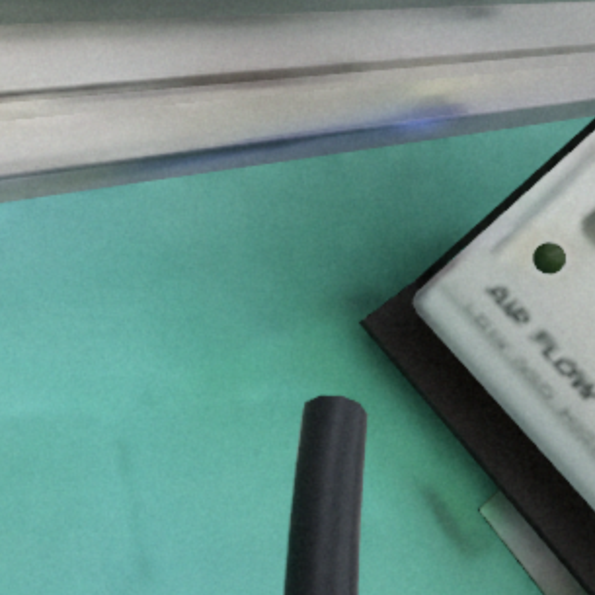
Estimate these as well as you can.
Question: Please report the distance between the lens and the small thin rectangle located at (502,515).
Answer: roughly 29.5 cm

Question: Camera distance of the spot at pixel (377,568)?
Answer: roughly 26.8 cm

Question: Quick one: depth of the spot at pixel (170,535)?
Answer: roughly 24.4 cm

